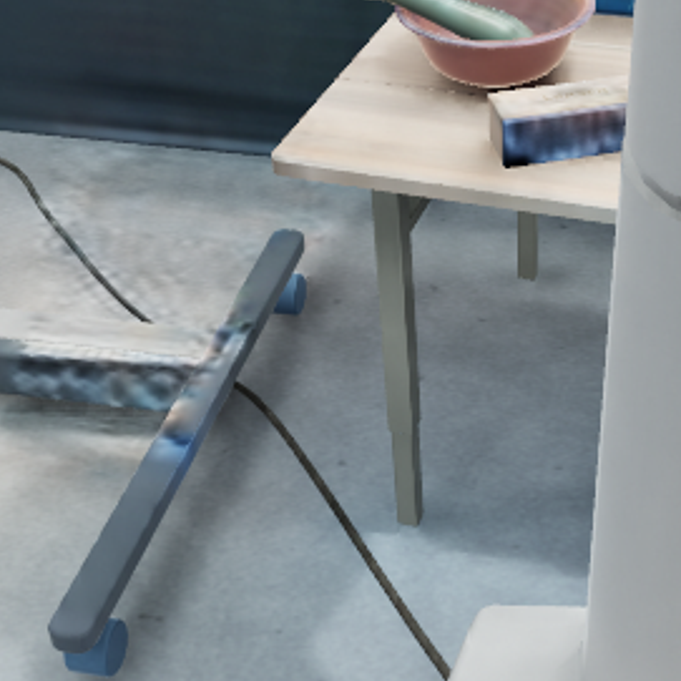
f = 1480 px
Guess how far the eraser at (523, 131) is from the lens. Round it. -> The eraser at (523, 131) sits about 108 centimetres away.
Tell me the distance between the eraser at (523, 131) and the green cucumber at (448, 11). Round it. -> Close to 17 centimetres.
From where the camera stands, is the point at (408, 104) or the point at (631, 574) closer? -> the point at (631, 574)
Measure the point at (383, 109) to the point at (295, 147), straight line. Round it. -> Around 9 centimetres.
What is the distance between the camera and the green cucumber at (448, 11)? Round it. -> It's about 119 centimetres away.
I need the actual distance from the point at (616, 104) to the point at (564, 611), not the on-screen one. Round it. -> Approximately 38 centimetres.
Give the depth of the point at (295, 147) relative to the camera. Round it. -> I'd estimate 115 centimetres.
